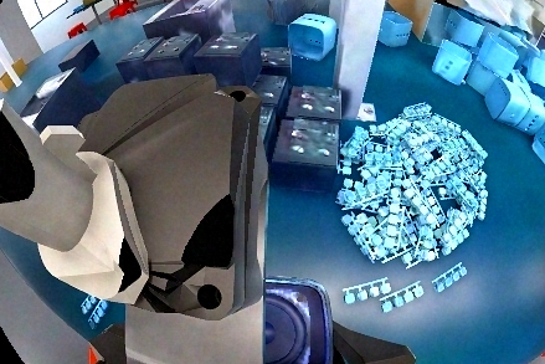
### What's the remaining forward stroke to the button strip near <387, 308>?
71 millimetres.

### Left or right: which way must the jaws travel to line up with the button strip near <387, 308>?
Right.

